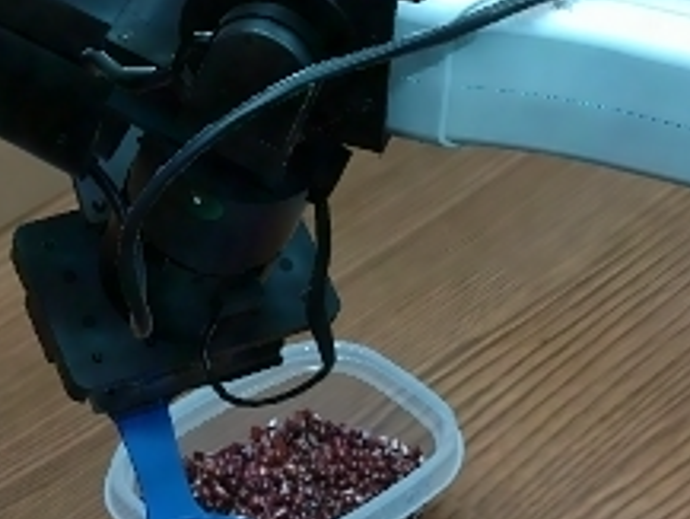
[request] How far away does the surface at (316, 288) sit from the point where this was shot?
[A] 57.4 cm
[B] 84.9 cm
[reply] B
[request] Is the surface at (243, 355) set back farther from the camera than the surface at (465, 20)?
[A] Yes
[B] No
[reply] A
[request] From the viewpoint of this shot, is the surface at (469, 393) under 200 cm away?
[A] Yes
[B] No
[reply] A
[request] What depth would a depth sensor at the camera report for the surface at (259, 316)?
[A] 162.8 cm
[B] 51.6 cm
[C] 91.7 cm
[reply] C
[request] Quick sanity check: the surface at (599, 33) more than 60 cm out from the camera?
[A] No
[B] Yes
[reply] B
